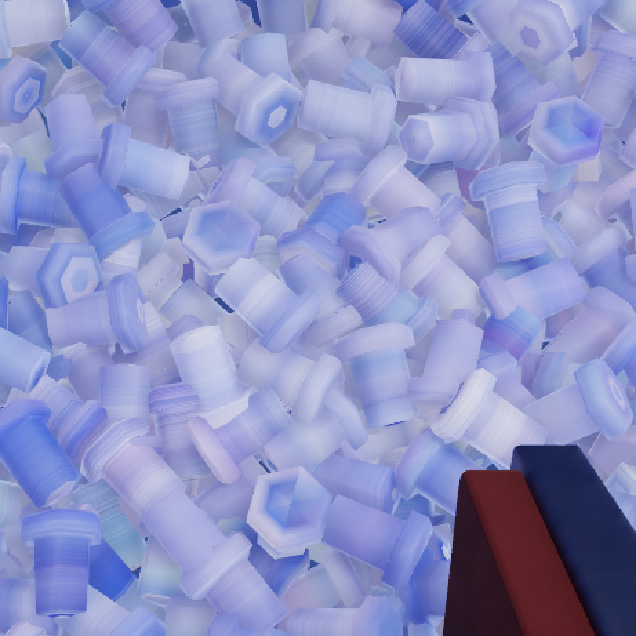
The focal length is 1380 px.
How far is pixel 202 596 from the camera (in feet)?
0.342

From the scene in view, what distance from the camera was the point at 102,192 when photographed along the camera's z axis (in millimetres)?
118

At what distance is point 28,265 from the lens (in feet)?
0.384

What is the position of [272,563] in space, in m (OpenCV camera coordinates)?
(-0.004, 0.020, 0.110)

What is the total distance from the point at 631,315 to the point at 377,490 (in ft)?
0.093

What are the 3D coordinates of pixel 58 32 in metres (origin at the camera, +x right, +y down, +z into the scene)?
(-0.024, -0.026, 0.128)

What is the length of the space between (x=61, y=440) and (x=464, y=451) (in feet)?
0.111

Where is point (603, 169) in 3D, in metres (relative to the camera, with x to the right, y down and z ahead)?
(0.026, -0.013, 0.131)

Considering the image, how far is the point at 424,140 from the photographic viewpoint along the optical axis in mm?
122

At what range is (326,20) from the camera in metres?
0.131

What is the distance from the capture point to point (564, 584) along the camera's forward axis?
0.064 metres

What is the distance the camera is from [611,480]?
117 mm

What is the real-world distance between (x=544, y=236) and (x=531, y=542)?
2.32 inches

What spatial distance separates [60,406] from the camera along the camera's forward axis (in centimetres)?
11.2

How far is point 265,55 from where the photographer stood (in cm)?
12.7
